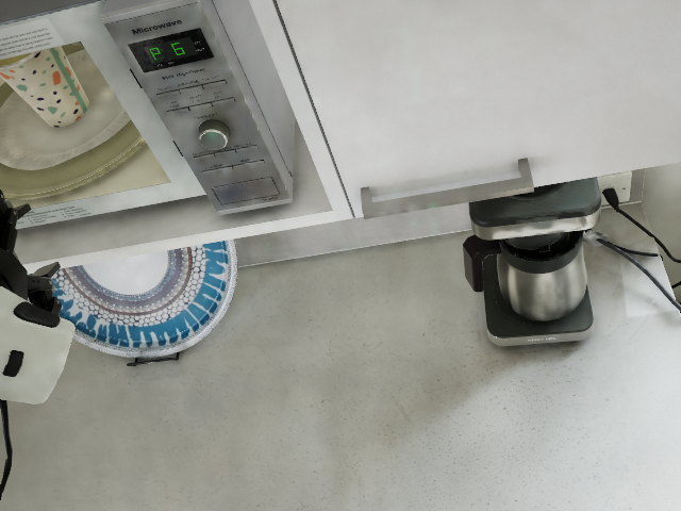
Is it more than 20 in from the camera to the steel coffee carafe at (540, 279)?
1: No
2: Yes
Answer: 2
Is it more than 100 in from the camera to the spot at (99, 411)?
1: No
2: Yes
Answer: 1
Is it more than 32 in from the camera to the spot at (654, 381)?
1: Yes
2: No
Answer: 1
